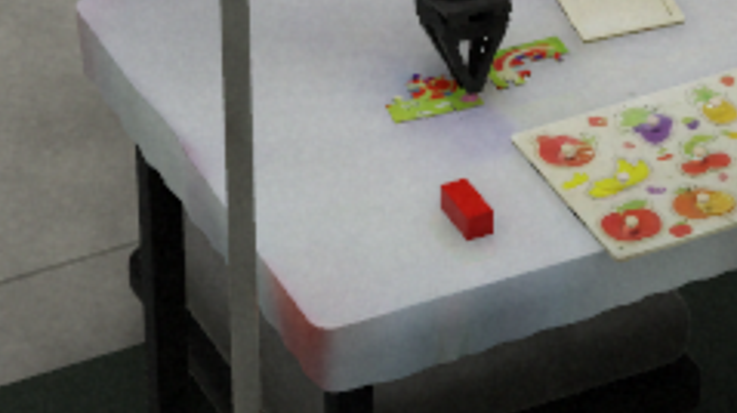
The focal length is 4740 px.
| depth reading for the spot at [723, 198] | 4.4 meters. |
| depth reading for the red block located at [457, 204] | 4.3 meters. |
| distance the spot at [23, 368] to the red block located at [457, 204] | 1.1 meters. |
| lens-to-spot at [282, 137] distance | 4.4 meters. |
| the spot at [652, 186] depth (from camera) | 4.4 meters. |
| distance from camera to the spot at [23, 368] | 5.3 meters. |
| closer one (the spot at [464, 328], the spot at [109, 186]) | The spot at [464, 328]. |
